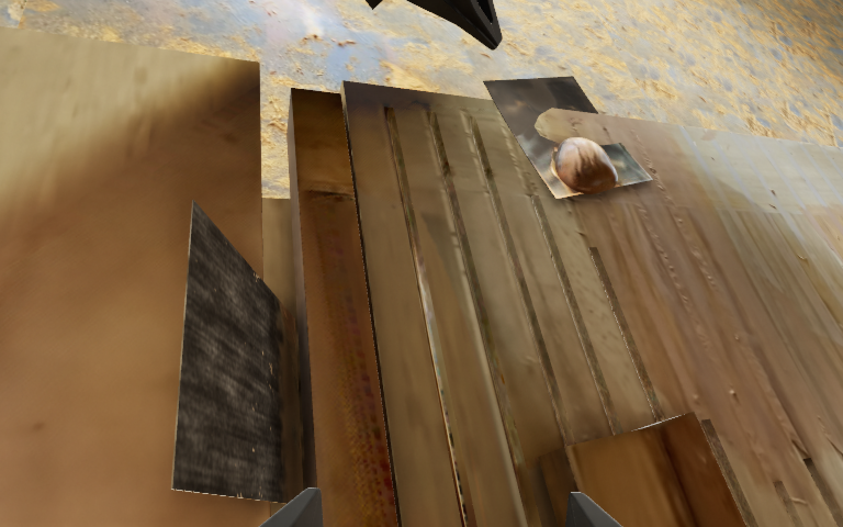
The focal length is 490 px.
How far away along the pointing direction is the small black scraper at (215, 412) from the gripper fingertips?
1.8 in
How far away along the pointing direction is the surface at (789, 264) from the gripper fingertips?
11.1 in
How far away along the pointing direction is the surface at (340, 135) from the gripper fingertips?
8.4 in
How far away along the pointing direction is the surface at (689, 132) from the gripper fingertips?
14.2 in
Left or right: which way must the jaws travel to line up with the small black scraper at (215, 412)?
left
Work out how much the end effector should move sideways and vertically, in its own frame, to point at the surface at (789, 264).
right 10.1 in; down 0.8 in
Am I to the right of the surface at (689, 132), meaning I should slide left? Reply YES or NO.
NO
